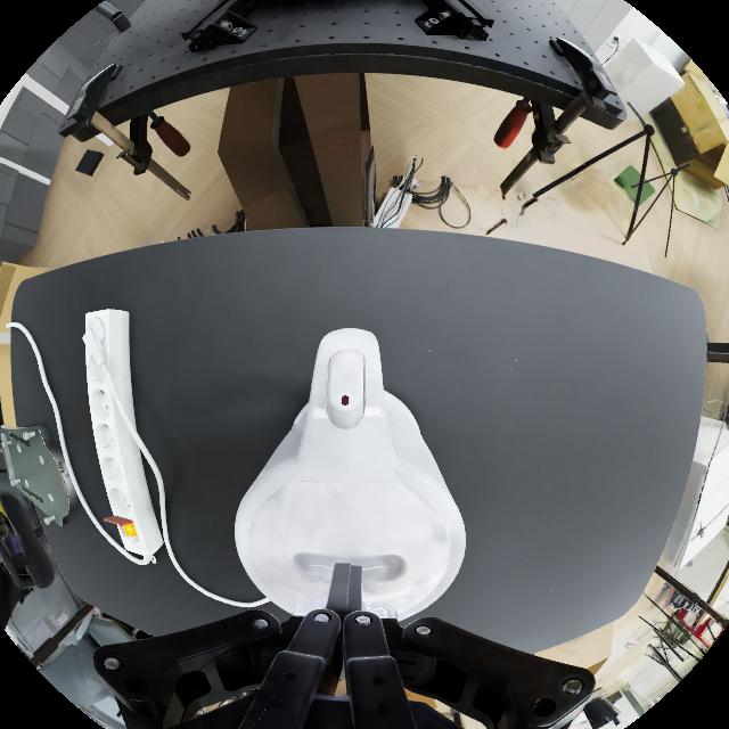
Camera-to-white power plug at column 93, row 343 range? 24.8cm
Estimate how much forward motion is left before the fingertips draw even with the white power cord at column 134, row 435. 13.1cm
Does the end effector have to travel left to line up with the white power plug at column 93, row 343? Yes
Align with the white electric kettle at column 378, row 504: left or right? Right
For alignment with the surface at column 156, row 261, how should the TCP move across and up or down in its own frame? 24.5cm left / 24.2cm up
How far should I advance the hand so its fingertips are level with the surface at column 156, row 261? 15.8cm
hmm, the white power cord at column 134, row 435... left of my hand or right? Left
